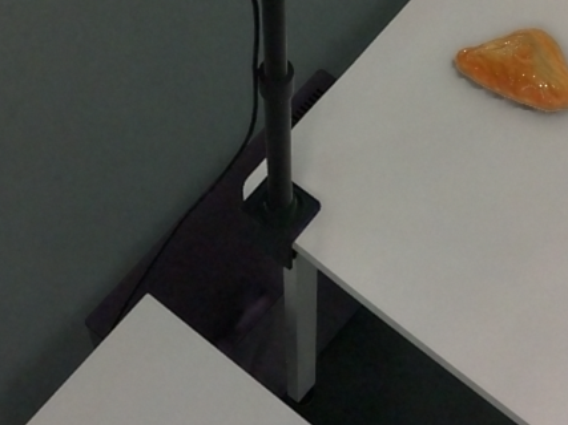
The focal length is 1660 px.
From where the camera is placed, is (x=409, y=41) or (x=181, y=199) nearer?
(x=409, y=41)

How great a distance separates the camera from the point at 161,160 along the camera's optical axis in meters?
2.82

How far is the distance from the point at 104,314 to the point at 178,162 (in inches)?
25.28

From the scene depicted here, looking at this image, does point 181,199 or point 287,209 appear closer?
point 287,209

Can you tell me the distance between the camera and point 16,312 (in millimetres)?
2712

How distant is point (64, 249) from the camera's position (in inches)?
108.47

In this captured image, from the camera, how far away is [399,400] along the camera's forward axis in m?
2.65

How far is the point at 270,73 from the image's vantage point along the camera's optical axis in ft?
5.19

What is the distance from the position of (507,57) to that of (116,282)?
1.00m

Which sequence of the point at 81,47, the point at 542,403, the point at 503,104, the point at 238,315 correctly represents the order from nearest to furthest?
the point at 542,403
the point at 503,104
the point at 238,315
the point at 81,47

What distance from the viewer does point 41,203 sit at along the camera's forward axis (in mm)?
2787

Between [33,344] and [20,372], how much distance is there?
0.05 m

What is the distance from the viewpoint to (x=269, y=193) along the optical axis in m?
1.85

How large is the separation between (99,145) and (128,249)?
19.9 cm

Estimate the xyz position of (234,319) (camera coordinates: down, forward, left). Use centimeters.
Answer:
(14.2, 220.9, 6.5)

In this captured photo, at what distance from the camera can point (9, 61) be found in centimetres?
289.4

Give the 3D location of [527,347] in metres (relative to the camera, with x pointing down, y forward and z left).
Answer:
(0.149, 1.844, -0.269)

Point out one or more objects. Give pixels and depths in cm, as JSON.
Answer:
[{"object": "golden brown pastry", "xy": [535, 60], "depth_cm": 194.7}, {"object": "black stand", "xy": [303, 207], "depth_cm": 190.3}]
